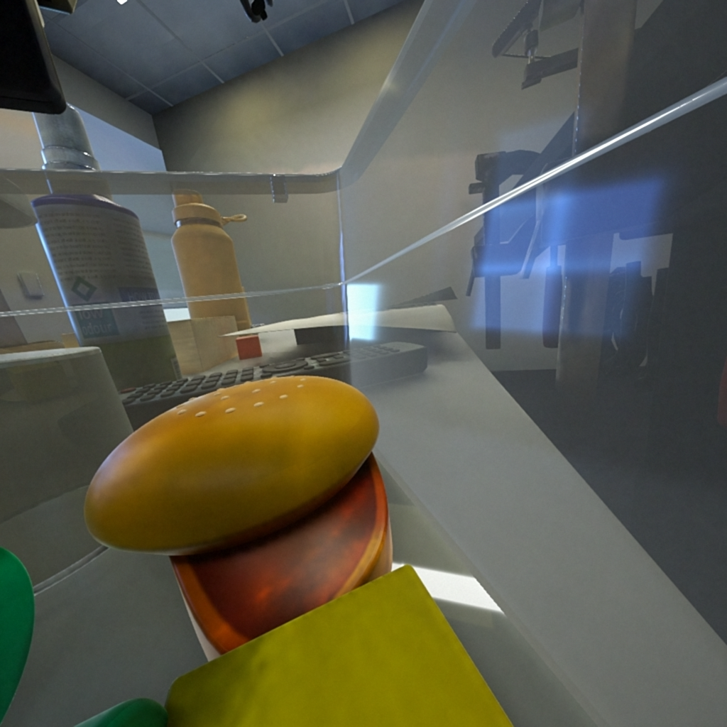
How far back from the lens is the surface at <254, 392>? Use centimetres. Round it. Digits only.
7
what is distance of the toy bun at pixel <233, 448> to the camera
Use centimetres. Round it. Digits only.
5
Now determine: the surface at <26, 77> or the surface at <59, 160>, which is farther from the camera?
surface at <59, 160>
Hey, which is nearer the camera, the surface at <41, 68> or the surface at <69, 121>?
surface at <41, 68>
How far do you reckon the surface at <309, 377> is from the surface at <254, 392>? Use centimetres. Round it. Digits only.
2
